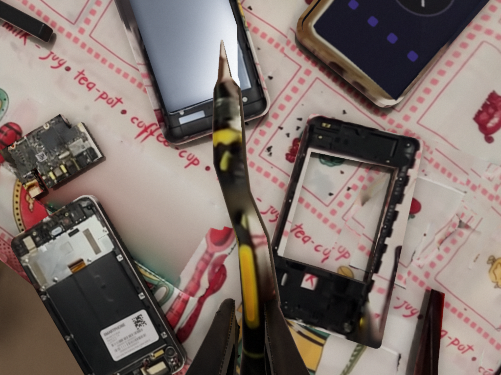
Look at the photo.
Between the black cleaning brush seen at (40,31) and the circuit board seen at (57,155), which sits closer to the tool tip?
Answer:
the circuit board
